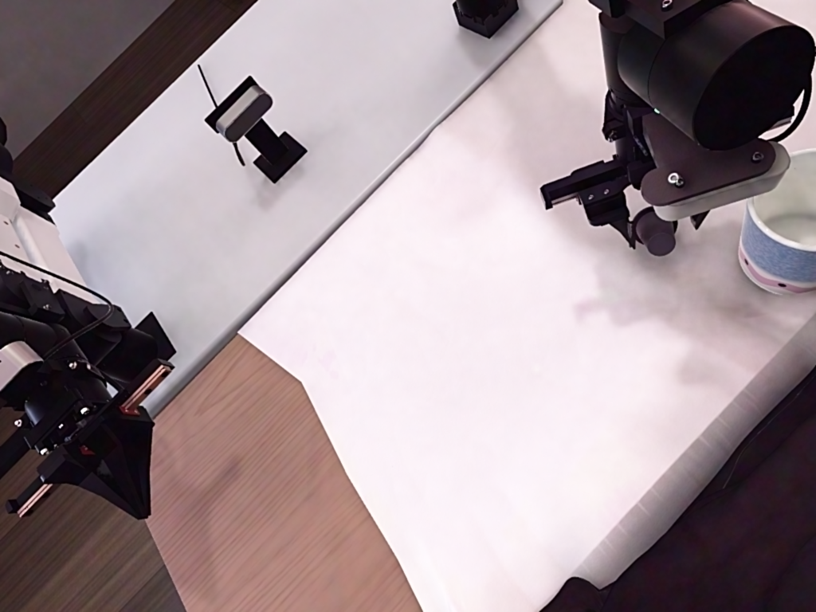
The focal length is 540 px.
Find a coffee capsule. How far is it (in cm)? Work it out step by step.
Location: (663, 239)
Opposite edges: (643, 243), (672, 223)
Apparent size = √((672 - 643)² + (243 - 223)²) = 35 px
Actual size ≈ 2.9 cm
Distance = focal length × actual size / apparent size = 540 × 2.9 / 35 = 44.7 cm
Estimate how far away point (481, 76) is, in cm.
62.6
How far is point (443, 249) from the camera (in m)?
0.559
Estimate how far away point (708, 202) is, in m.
0.307
